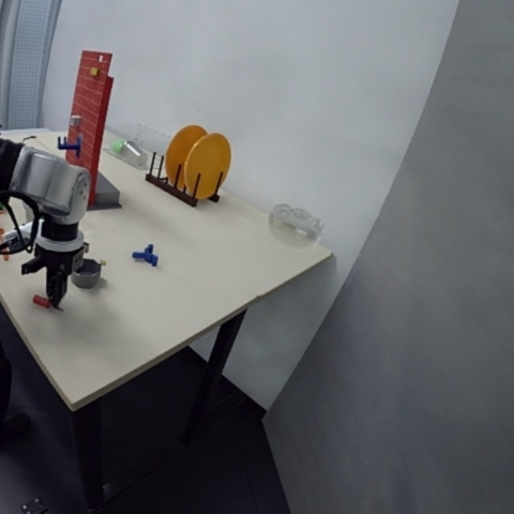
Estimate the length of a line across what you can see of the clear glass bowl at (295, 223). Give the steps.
Real size ≈ 15.5 cm
Opposite edges: (265, 218), (322, 237)
Size in pixels = sqrt((322 - 265)^2 + (237 - 218)^2) = 60 px
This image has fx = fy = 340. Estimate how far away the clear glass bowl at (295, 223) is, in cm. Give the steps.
Depth = focal length * real size / size in pixels = 340 * 15.5 / 60 = 87.8 cm
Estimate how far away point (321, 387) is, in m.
0.95
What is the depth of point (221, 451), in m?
1.11
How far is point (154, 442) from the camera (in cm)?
106.8
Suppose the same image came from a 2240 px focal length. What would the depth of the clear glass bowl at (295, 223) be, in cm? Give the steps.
Depth = focal length * real size / size in pixels = 2240 * 15.5 / 60 = 578.7 cm
